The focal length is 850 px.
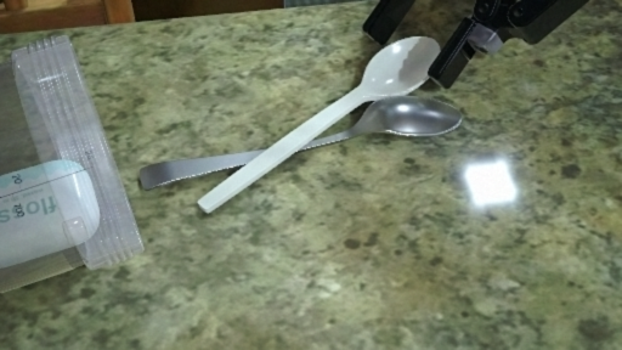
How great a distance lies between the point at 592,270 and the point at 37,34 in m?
0.346

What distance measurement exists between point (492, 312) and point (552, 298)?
0.029 meters

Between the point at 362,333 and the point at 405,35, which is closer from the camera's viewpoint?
the point at 362,333

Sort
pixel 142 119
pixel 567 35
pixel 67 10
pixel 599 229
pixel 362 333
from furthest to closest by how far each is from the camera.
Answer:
pixel 67 10, pixel 567 35, pixel 142 119, pixel 599 229, pixel 362 333

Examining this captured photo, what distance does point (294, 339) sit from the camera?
14.33 inches

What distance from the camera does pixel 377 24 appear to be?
18.77 inches

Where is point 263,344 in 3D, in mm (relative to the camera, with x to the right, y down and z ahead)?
(-21, 73, 362)

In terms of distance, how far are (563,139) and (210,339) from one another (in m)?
0.216

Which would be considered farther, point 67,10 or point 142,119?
point 67,10

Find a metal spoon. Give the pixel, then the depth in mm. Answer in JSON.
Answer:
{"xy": [380, 112], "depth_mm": 443}

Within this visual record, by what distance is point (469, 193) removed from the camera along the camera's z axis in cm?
42.2

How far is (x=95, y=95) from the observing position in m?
0.474

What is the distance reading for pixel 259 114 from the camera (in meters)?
0.463

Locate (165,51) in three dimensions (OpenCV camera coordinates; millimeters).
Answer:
(-86, -73, 501)

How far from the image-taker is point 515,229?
0.406 metres

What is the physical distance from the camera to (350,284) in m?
0.384

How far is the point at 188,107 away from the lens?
1.532 ft

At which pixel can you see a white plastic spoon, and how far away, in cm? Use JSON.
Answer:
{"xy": [393, 74], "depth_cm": 48.2}

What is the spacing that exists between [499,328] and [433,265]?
43 millimetres
